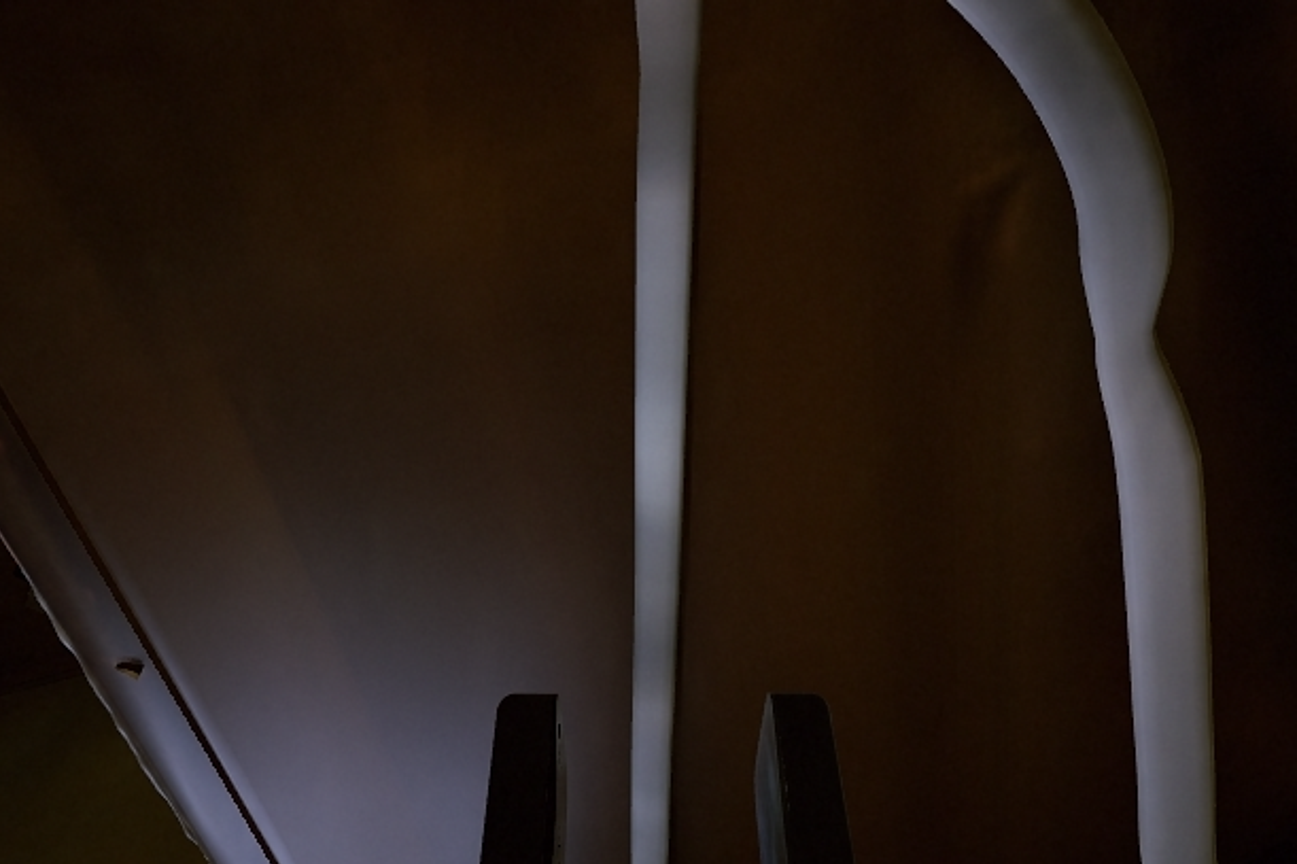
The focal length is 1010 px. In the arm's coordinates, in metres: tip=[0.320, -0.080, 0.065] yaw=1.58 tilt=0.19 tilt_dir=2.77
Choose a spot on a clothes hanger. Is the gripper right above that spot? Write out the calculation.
Clothes hanger: at (1160, 595)
Spot straight below the gripper: (636, 543)
Error right in the picture ≈ 0.074 m
Error up in the picture ≈ 0.000 m
Picture right, in the arm's axes = (cos(yaw), sin(yaw)) = (cos(1.58), sin(1.58)) = (-0.009, 1.000)
Picture up, in the arm's axes = (-sin(yaw), cos(yaw)) = (-1.000, -0.009)
Move = error right · picture right + error up · picture up = 0.074 · (-0.009, 1.000) + 0.000 · (-1.000, -0.009) = (-0.001, 0.074) m
New position = tip + move = (0.320, -0.080) + (-0.001, 0.074) = (0.319, -0.006) m
Length of the move = √((-0.001)² + 0.074²) = 0.074 m
Lined up (within 0.02 m)? 0.074 ≥ 0.02, so no
